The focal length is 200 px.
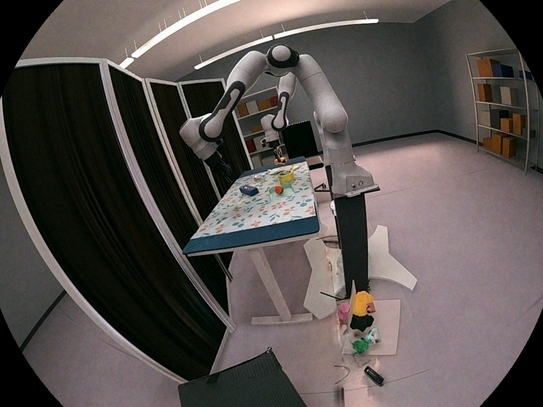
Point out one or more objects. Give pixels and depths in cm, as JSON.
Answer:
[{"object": "office chair", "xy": [299, 145], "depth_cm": 261.2}, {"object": "light green dustpan", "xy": [287, 188], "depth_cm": 111.5}]

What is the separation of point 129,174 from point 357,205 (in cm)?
101.8

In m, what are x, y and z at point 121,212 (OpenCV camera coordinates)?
(-0.591, 0.034, 0.634)

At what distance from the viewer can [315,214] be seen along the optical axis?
0.778 metres

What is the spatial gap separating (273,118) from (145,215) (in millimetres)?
906

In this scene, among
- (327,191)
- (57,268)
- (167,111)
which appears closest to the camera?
(57,268)

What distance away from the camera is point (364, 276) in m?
1.039

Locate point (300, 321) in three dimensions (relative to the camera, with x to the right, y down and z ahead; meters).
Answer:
(0.184, 0.740, 1.094)

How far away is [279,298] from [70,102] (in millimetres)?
1327

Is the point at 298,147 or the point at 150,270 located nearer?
the point at 150,270

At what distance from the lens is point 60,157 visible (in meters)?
0.383

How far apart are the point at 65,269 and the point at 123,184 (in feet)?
1.380

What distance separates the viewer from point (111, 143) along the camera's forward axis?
61.6cm

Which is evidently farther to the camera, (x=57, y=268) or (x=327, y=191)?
(x=327, y=191)

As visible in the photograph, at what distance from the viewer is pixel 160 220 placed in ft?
2.744

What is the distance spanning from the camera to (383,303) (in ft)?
3.286

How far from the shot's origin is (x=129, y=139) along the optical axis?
0.721 m

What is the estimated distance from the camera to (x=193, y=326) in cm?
84.5
